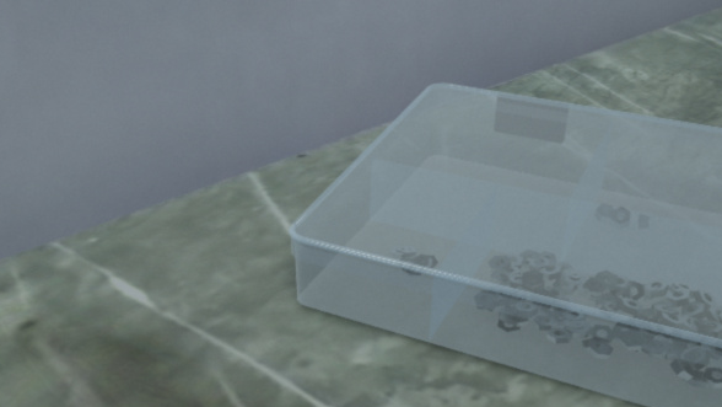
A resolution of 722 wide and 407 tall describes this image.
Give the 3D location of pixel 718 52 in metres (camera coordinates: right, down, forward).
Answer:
(0.208, -0.088, 0.565)

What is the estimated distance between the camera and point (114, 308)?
1.075 ft

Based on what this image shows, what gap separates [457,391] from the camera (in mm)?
294

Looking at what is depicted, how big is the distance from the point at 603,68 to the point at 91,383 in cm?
35.3

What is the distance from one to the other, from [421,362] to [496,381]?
0.95 inches

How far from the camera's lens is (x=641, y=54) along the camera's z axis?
1.835 feet

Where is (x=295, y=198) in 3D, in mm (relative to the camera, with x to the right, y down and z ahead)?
(-27, -2, 399)

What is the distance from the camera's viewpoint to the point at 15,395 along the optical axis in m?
0.287

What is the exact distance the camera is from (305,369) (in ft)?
0.989

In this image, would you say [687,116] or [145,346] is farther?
[687,116]

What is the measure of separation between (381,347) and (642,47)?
333 millimetres

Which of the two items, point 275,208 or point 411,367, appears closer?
point 411,367

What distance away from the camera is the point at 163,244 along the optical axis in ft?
1.199

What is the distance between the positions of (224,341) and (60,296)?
0.065 metres

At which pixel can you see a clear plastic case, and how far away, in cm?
(518,274), 29.5 cm

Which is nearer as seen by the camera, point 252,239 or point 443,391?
point 443,391

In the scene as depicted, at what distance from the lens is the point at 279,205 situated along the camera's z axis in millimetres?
393

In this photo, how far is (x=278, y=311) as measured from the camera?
1.077 feet
